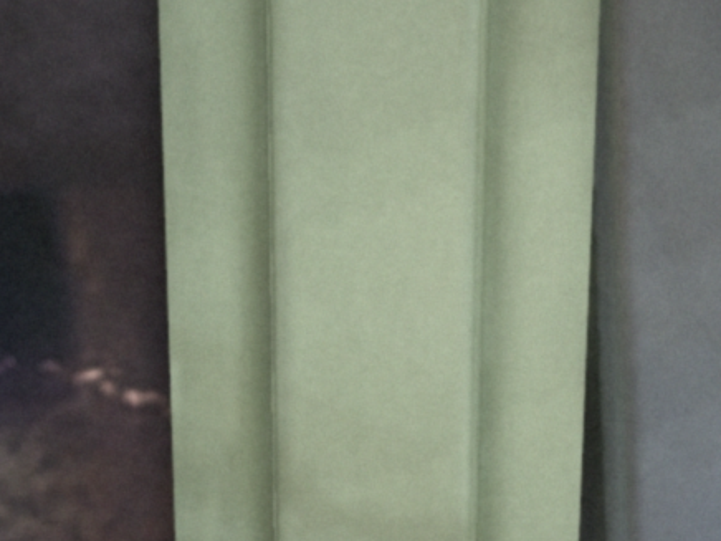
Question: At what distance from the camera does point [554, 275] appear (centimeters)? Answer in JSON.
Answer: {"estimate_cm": 22.5}

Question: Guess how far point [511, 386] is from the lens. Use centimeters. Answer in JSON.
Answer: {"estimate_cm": 22.9}

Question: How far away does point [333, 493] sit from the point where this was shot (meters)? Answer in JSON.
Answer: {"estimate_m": 0.227}

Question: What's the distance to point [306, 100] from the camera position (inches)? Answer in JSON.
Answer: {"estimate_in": 8.4}

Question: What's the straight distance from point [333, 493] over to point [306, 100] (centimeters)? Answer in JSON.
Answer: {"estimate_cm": 7.5}

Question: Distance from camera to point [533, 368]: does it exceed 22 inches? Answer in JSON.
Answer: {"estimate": false}

